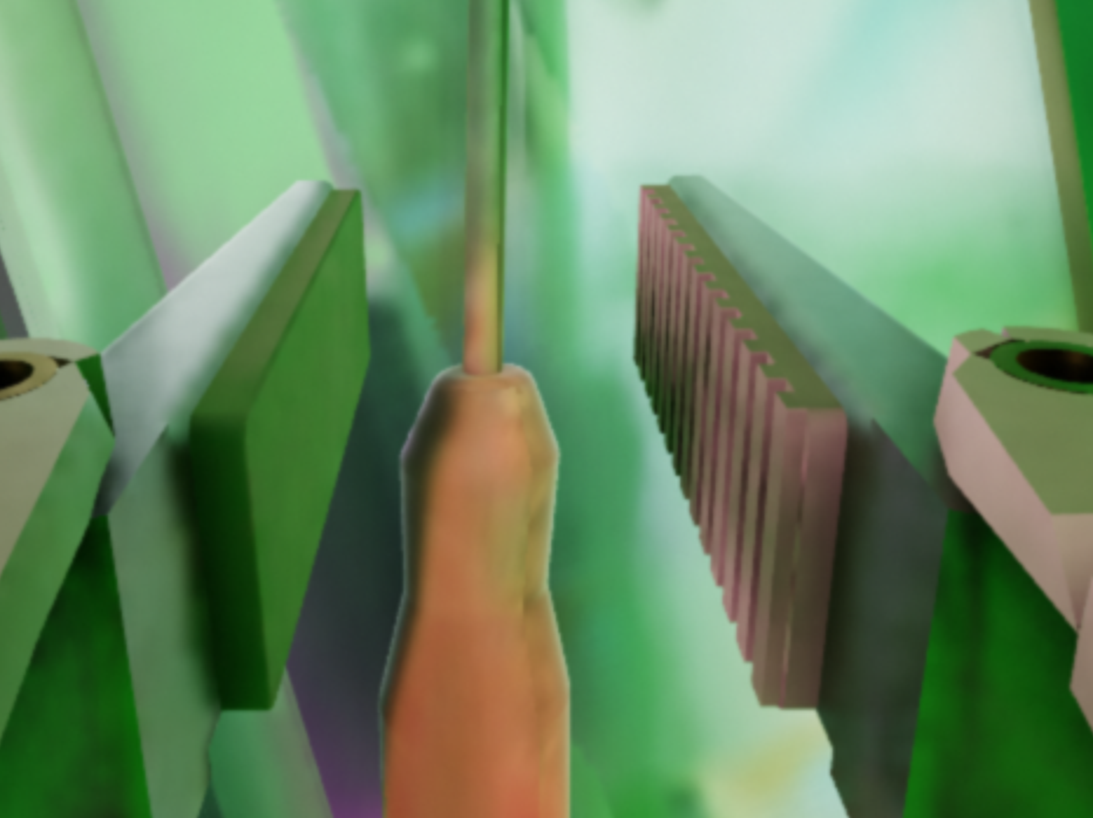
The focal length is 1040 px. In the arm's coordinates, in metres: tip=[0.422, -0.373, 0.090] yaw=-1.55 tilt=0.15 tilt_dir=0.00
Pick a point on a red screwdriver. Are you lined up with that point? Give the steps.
Red screwdriver: pixel (500, 659)
Where the gripper would land: (496, 239)
Gap right in the image ≈ 0.000 m
Gap up in the image ≈ -0.056 m
Image right, in the arm's axes = (cos(yaw), sin(yaw)) = (cos(-1.55), sin(-1.55)) = (0.021, -1.000)
Image up, in the arm's axes = (-sin(yaw), cos(yaw)) = (1.000, 0.021)
Move = gap right * image right + gap up * image up = 0.000 * (0.021, -1.000) + (-0.056) * (1.000, 0.021) = (-0.056, -0.001) m
New position = tip + move = (0.422, -0.373) + (-0.056, -0.001) = (0.366, -0.374) m
Distance to move = sqrt((-0.056)^2 + (-0.001)^2) = 0.056 m
Lined up (within 0.02 m)? 0.056 >= 0.02, so no
